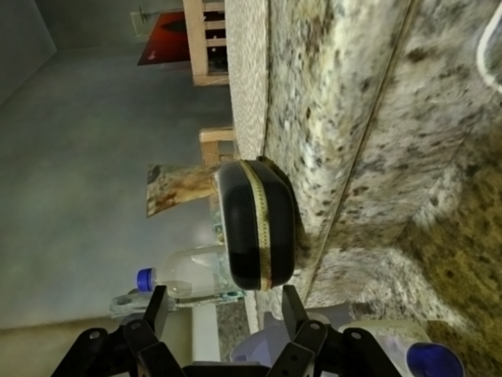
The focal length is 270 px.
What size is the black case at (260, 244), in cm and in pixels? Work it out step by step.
True span ≈ 12.9 cm
Opposite edges: (251, 160), (266, 291)
Span in pixels = √((266 - 251)² + (291 - 160)²) = 132 px
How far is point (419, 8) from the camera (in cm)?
13.0
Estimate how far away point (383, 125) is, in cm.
17.5
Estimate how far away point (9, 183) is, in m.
1.60
